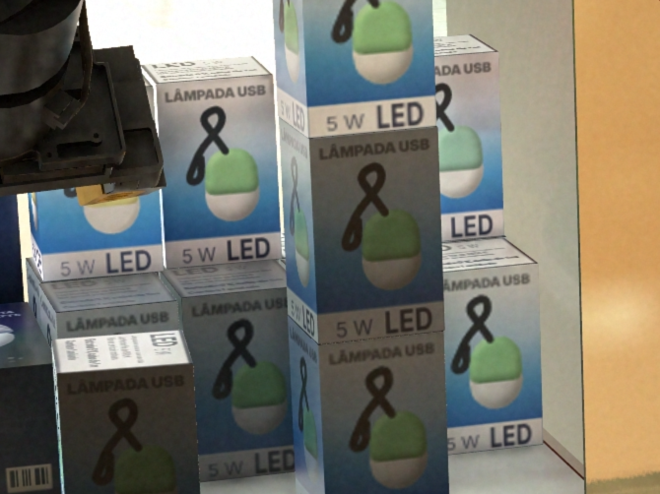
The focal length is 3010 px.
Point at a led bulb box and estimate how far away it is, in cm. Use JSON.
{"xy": [343, 183], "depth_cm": 133.8}
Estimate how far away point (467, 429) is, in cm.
149.4
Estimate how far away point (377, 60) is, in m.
1.329
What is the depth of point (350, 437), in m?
1.366
